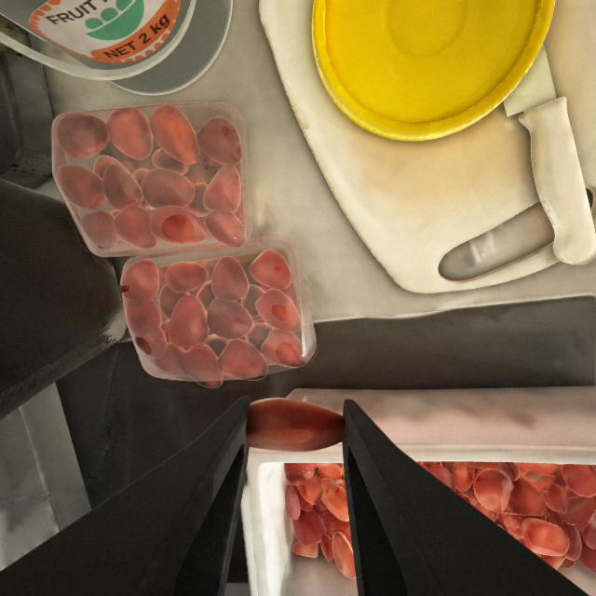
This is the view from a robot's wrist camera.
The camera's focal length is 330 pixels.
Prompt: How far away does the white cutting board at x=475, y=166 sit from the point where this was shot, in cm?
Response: It's 25.9 centimetres away.

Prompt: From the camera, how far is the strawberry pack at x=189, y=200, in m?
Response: Around 0.242 metres.

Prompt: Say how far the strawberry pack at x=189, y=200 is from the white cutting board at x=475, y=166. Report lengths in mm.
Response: roughly 224 millimetres

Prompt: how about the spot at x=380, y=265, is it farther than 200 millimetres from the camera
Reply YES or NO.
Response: YES

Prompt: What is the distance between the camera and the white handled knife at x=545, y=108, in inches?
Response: 9.1 inches or so.

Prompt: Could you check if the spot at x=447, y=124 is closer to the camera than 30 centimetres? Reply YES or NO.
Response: YES

